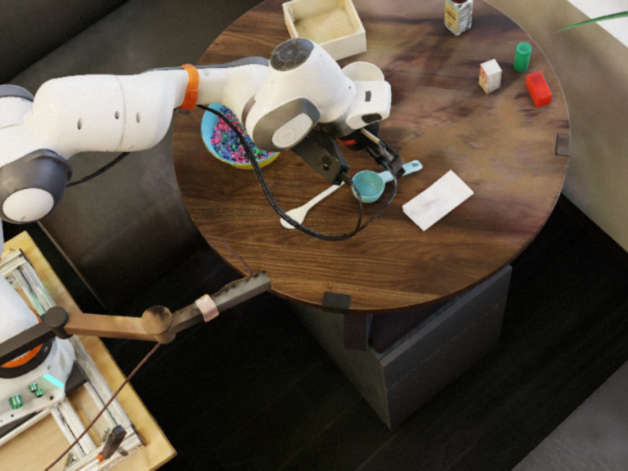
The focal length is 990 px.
Find the distance between the white paper towel at (455, 190) and the camera.

1.83 metres

Does the red block at (538, 89) sit beyond the 1 metre mark from the camera? (Y/N)

Y

At what distance from the camera does the bowl at (205, 126) appear?

1.88 metres

Order pixel (114, 277) and the spice jar at (454, 18) by distance to the camera: which is closest?

the spice jar at (454, 18)

From where this photo was taken, how far away is pixel (360, 78)?

1.88 metres

distance from camera to pixel (368, 145)?

1.64 metres

Tell me how far into the scene pixel (600, 454) sits, measured from the camera.

2.25 metres

